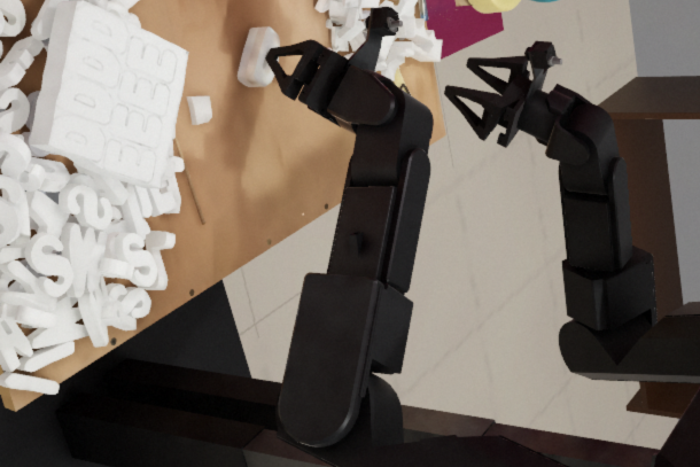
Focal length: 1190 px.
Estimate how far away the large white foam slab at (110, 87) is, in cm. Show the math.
Real size ≈ 14.8 cm
Endpoints: (92, 170), (126, 20)
Apparent size = √((126 − 92)² + (170 − 20)²) = 154 px
Depth = focal length × real size ÷ apparent size = 1190 × 14.8 ÷ 154 = 114.4 cm
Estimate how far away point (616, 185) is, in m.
1.505
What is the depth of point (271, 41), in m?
1.403
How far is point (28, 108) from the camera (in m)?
1.119
